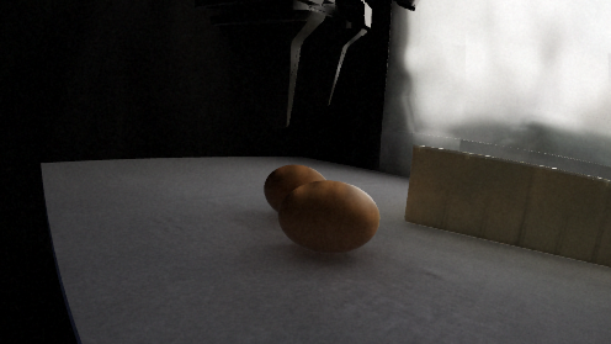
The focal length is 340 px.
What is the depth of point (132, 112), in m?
0.872
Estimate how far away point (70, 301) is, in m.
0.107
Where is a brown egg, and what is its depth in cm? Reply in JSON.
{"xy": [352, 212], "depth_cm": 17.9}
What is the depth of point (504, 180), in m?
0.242
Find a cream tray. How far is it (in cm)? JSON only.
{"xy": [527, 192], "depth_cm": 23.2}
